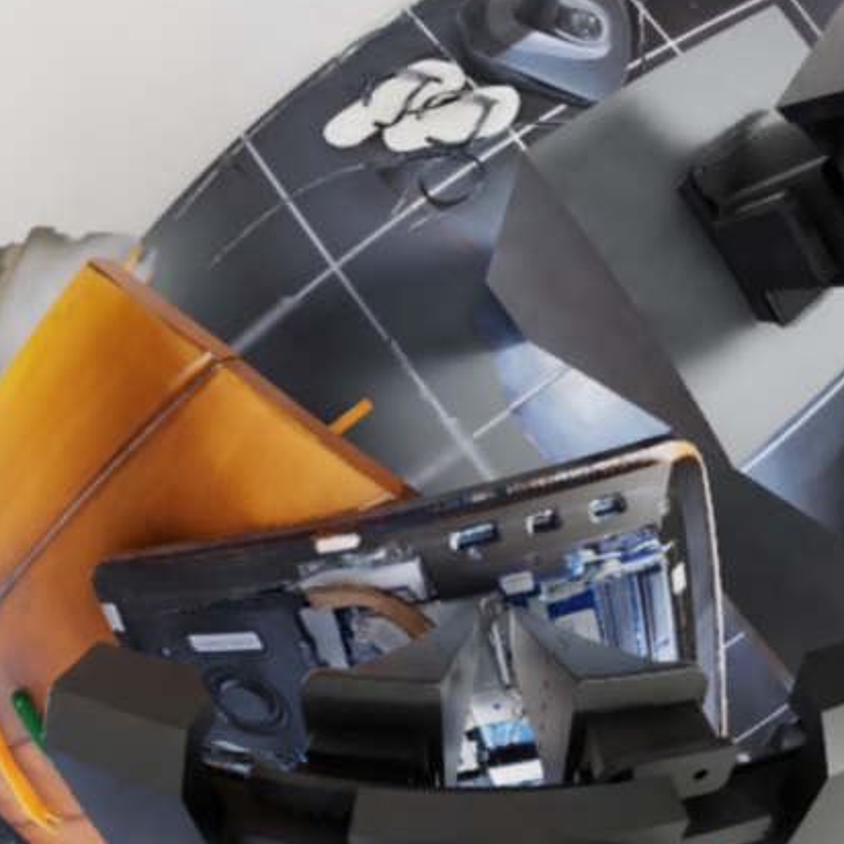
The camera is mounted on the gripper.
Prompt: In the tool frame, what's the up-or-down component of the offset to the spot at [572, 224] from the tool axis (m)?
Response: 0.130 m up

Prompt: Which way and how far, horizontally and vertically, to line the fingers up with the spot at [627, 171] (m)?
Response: 0.047 m right, then 0.149 m up

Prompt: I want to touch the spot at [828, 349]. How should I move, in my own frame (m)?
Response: 0.135 m right, then 0.087 m up, then 0.025 m forward

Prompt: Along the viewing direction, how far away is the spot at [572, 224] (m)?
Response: approx. 0.174 m

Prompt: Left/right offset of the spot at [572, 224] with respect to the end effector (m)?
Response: 0.028 m right

